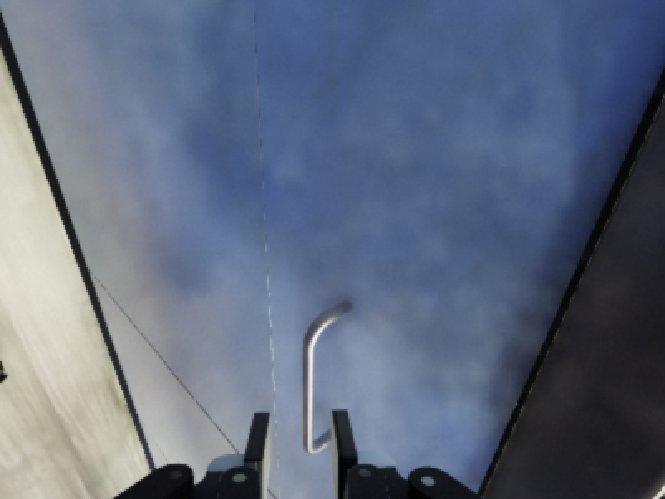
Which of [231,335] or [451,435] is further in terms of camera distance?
[231,335]

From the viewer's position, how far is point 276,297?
0.264 meters

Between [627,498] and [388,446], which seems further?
[388,446]

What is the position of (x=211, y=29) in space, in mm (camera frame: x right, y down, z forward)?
(-63, -112, 215)

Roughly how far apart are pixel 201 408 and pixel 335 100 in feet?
1.464

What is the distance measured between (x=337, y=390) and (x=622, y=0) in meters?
0.214

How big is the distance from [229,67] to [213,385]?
32.8 centimetres

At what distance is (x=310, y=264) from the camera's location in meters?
0.224

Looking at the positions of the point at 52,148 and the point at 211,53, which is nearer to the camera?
the point at 211,53

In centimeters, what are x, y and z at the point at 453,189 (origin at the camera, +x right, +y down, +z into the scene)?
(4.0, -2.0, 14.8)

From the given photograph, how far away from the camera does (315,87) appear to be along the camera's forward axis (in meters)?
0.177

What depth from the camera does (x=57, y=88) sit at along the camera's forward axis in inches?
18.15

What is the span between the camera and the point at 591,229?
0.400ft

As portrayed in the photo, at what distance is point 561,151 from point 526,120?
0.042 feet

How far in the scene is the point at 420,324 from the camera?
0.595ft

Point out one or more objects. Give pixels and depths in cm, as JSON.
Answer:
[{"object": "cabinet door", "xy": [128, 155], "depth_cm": 36.9}]

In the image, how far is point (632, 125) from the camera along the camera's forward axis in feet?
0.354

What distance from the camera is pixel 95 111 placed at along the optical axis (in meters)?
0.393
